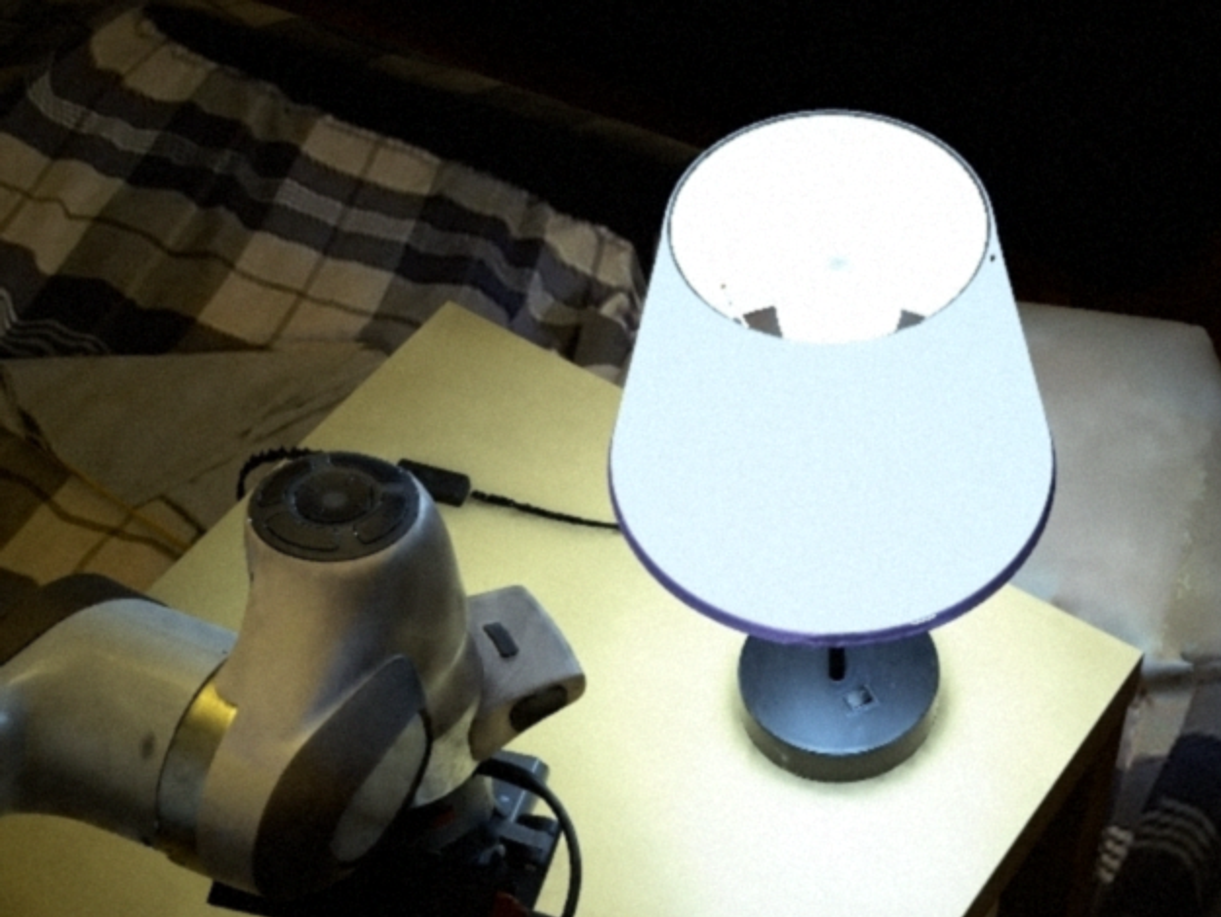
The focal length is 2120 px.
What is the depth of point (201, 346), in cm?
203.3
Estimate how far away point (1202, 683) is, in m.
1.774
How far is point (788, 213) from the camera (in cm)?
106.7
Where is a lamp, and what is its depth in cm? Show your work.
Location: (923, 480)
Edge pixels: (611, 503), (1037, 391)
Apparent size = sqrt((1037 - 611)**2 + (503 - 391)**2) = 440 px
Actual size ~ 21.7 cm
Depth = focal length * actual size / apparent size = 2120 * 21.7 / 440 = 104.6 cm
